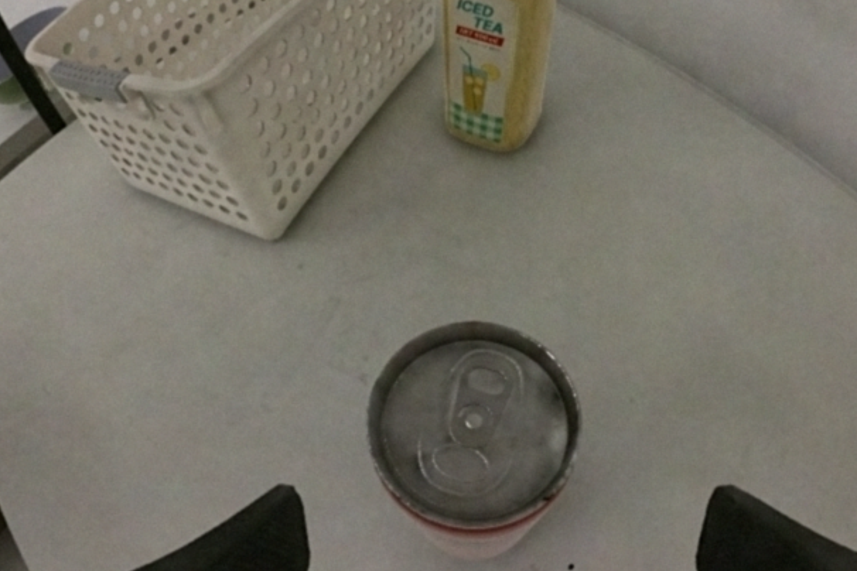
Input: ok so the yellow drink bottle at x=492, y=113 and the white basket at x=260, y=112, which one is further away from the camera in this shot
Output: The yellow drink bottle.
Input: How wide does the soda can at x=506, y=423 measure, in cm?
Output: 5.7 centimeters.
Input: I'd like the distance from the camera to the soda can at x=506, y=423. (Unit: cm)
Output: 14.0 centimeters.
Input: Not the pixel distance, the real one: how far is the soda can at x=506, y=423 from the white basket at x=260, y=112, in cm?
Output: 21.3 centimeters.
